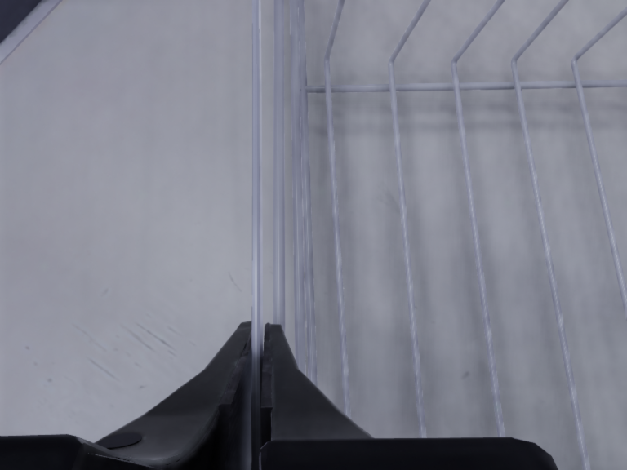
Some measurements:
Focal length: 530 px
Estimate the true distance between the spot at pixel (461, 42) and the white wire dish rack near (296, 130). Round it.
~0.14 m
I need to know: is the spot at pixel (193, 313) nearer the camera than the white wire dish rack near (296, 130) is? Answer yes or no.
No
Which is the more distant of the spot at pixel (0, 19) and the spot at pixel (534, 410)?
The spot at pixel (0, 19)
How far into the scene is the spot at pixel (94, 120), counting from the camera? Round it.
~0.28 m
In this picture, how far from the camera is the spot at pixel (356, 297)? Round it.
~0.26 m
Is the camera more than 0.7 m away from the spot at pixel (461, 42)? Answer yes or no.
No
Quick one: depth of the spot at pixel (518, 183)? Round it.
~0.27 m
